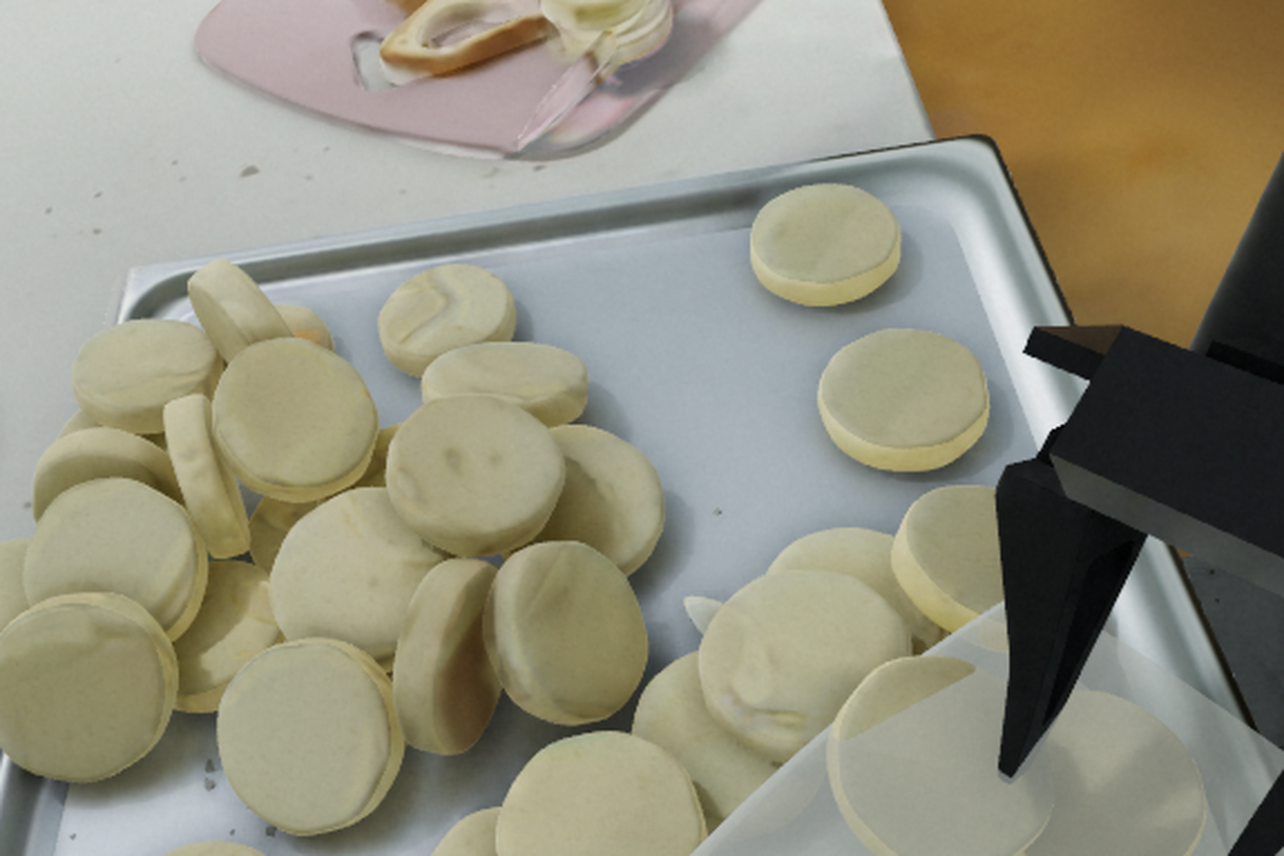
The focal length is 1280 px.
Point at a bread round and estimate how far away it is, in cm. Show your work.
Pixel: (918, 676)
Endpoints: (835, 718), (949, 657)
Span in the image = sqrt((949 - 835)^2 + (718 - 657)^2) = 129 px
Real span ≈ 3.3 cm
Depth = focal length * real span / span in the image = 1280 * 3.3 / 129 = 32.7 cm
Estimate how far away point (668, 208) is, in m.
0.490
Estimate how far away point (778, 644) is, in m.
0.340
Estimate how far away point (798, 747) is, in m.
0.323
